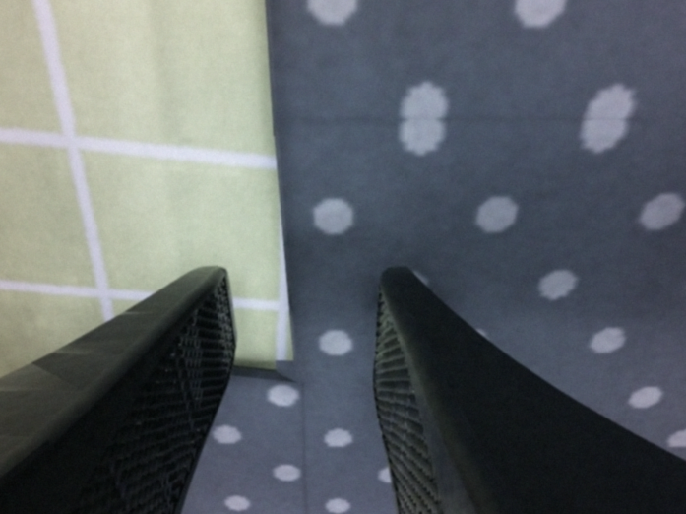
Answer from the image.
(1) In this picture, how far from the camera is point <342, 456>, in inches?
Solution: 4.9
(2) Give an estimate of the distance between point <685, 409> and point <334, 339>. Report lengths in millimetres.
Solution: 107
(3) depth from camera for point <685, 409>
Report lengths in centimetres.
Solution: 11.6
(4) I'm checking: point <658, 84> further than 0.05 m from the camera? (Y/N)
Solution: Y
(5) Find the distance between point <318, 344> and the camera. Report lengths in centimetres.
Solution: 10.3
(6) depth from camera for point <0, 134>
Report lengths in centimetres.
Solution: 8.3
